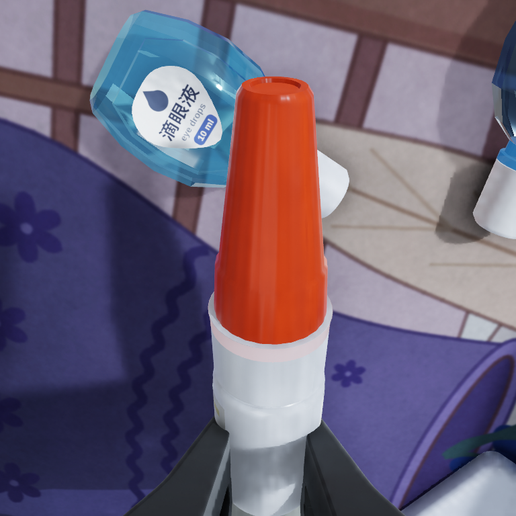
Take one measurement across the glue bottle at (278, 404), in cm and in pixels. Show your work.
Real size ≈ 2.0 cm
Edge pixels: (213, 403), (322, 406)
Size in the image = √((322 - 213)² + (406 - 403)²) = 109 px
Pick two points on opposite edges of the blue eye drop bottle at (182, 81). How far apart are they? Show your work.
Real size ≈ 2.9 cm
Edge pixels: (147, 165), (206, 28)
Size in the image = √((206 - 147)² + (165 - 28)²) = 149 px
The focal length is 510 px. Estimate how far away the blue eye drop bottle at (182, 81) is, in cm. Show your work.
Depth = focal length · real size / size in the image = 510 · 2.9 / 149 = 9.9 cm
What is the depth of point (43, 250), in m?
0.131
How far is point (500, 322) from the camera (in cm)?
13.7
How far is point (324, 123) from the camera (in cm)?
11.5
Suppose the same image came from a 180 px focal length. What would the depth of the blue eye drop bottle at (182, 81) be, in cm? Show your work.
Depth = focal length · real size / size in the image = 180 · 2.9 / 149 = 3.5 cm
